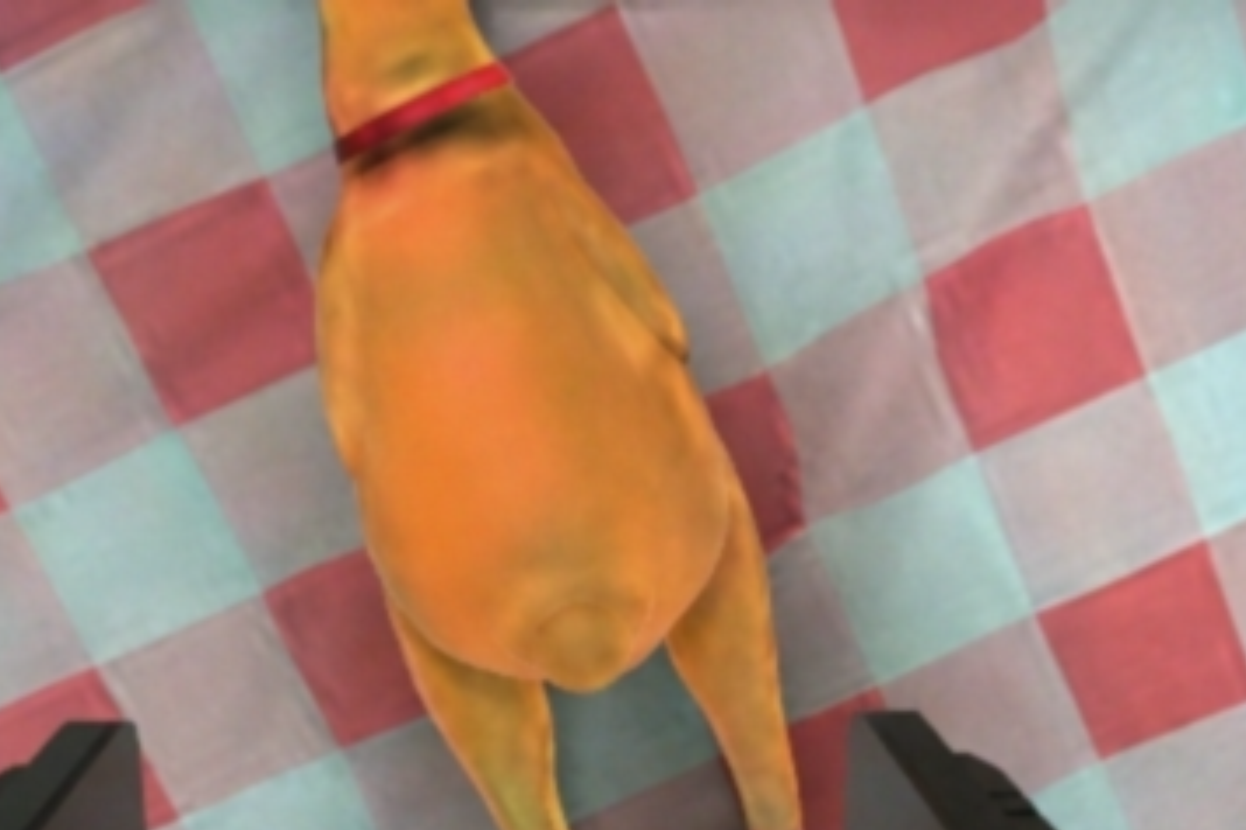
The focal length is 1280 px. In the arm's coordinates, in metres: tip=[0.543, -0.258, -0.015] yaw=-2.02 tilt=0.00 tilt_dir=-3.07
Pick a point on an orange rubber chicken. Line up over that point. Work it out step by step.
Orange rubber chicken: at (614, 502)
Going straight down, the gripper lands at: (500, 594)
Error right in the image ~ 0.020 m
Error up in the image ~ 0.016 m
Image right, in the arm's axes = (cos(yaw), sin(yaw)) = (cos(-2.02), sin(-2.02)) = (-0.434, -0.901)
Image up, in the arm's axes = (-sin(yaw), cos(yaw)) = (0.901, -0.434)
Move = error right * image right + error up * image up = 0.020 * (-0.434, -0.901) + 0.016 * (0.901, -0.434) = (0.006, -0.025) m
Goal = tip + move = (0.543, -0.258) + (0.006, -0.025) = (0.549, -0.283) m
Distance to move = sqrt(0.006**2 + (-0.025)**2) = 0.026 m
Lined up before moving (within 0.02 m)? 0.026 >= 0.02, so no
